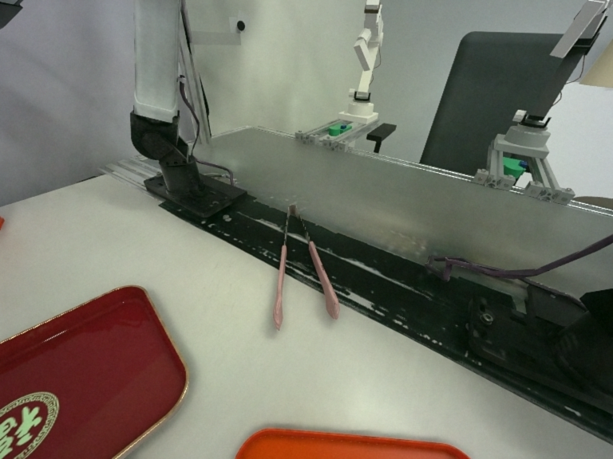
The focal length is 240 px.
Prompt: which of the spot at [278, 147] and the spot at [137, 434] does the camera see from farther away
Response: spot at [278, 147]

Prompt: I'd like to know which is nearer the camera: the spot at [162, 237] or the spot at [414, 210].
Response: spot at [162, 237]

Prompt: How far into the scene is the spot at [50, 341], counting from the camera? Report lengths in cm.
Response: 24.8

